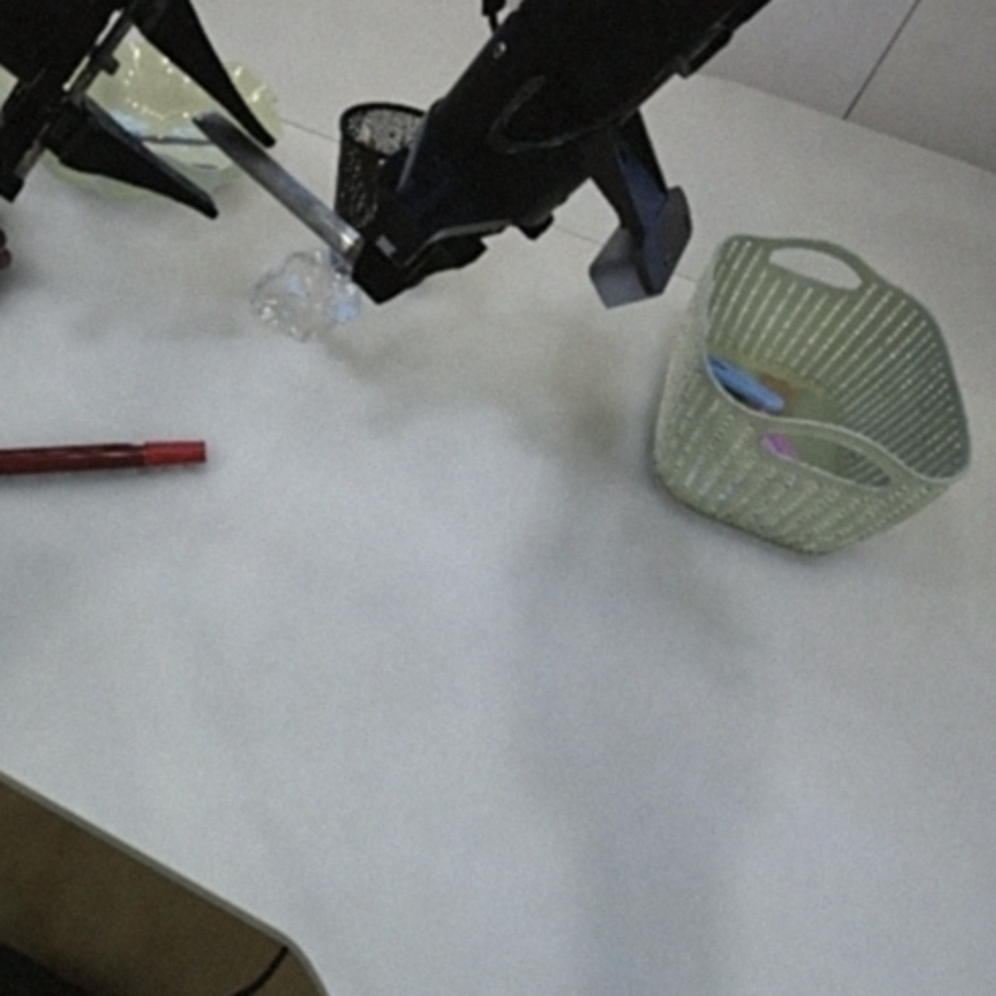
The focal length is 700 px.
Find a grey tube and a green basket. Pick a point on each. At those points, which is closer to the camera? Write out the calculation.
Grey tube: at (314, 220), depth ≈ 34.7 cm
Green basket: at (850, 523), depth ≈ 38.4 cm
Compare the depths: 34.7 < 38.4
Closer to the camera: grey tube
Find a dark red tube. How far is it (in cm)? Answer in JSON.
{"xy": [53, 458], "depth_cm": 36.2}
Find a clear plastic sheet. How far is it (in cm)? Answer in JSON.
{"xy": [305, 275], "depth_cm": 49.1}
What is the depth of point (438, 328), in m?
0.51
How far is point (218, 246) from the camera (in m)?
0.53
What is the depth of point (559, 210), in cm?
66.5
